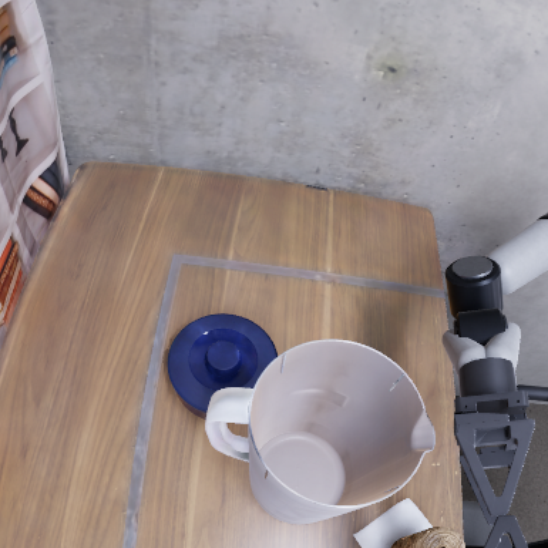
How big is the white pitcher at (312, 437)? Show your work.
Real span ≈ 19.2 cm
Endpoints: (249, 475), (411, 380)
Span in the image = sqrt((411 - 249)^2 + (475 - 380)^2) = 188 px
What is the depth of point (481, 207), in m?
0.94
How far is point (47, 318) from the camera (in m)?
0.69
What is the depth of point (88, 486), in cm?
57.9
